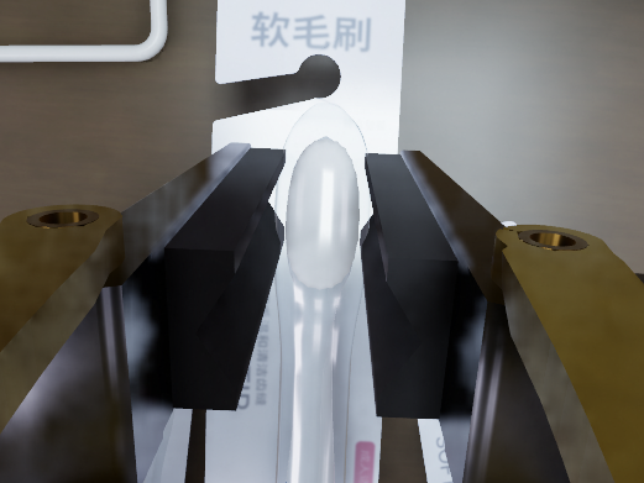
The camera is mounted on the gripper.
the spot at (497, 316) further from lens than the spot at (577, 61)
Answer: No.
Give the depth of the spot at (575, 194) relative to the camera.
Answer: 194 millimeters.
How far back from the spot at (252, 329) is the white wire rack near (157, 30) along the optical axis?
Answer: 101 millimeters.
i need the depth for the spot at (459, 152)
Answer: 193 millimeters.
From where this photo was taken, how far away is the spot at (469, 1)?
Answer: 189 millimeters.
